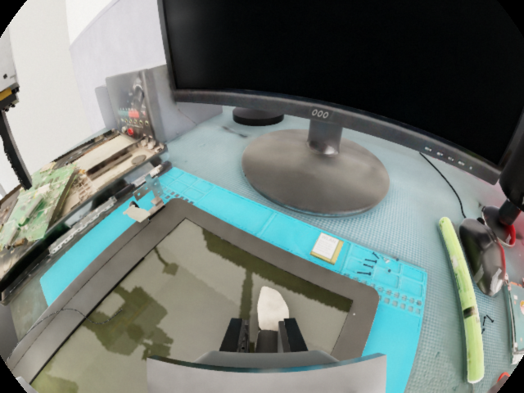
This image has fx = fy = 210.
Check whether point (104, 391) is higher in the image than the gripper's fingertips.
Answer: No
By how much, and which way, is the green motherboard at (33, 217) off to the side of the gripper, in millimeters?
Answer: Left by 321 millimeters
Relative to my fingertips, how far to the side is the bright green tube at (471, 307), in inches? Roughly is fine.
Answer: Right by 8 inches
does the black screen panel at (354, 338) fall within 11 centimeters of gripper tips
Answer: Yes
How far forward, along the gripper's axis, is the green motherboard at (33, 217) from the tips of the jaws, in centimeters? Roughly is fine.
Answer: Around 6 centimeters
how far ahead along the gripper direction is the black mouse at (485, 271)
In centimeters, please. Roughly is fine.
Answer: Around 3 centimeters
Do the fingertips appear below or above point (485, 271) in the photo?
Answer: Below
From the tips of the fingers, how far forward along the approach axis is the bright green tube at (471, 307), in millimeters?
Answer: Around 13 millimeters
